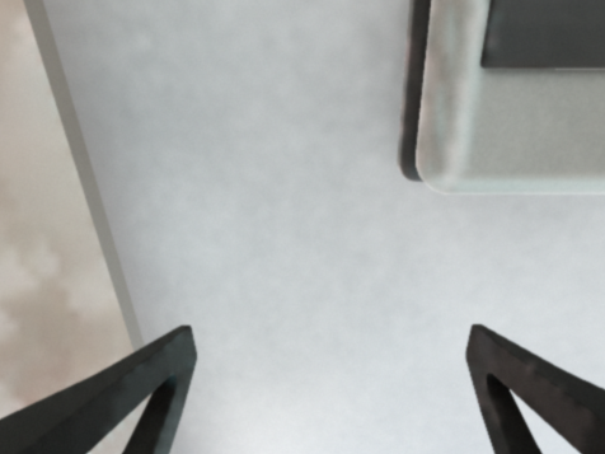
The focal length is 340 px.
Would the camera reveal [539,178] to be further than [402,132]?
No

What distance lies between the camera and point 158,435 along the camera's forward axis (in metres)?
0.093

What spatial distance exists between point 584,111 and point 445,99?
138 mm

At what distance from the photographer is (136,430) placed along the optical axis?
0.094 meters

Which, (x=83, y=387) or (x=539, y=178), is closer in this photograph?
(x=83, y=387)

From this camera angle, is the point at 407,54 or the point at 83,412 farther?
the point at 407,54

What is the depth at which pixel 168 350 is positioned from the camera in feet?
0.317

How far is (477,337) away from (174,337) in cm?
8.9

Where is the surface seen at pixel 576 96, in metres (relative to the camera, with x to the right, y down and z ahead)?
(0.271, -0.129, 0.313)

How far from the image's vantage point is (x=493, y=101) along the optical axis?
321mm

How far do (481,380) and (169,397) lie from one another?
9.0 cm

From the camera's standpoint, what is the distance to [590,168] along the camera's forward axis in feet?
1.115

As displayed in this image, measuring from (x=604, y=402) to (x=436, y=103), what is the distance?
33.7 cm

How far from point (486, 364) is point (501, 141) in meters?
0.314

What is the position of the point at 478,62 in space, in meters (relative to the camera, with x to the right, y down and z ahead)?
(0.168, -0.155, 0.309)

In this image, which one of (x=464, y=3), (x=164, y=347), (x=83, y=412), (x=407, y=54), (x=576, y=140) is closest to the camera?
(x=83, y=412)

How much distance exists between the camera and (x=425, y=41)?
0.381 m

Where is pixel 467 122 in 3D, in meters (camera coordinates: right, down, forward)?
(0.169, -0.106, 0.333)

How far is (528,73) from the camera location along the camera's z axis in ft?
1.012

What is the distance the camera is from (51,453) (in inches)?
2.38

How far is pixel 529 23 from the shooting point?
286 millimetres

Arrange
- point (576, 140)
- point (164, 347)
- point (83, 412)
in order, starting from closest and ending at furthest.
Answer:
point (83, 412) → point (164, 347) → point (576, 140)

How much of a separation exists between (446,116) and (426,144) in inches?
1.50
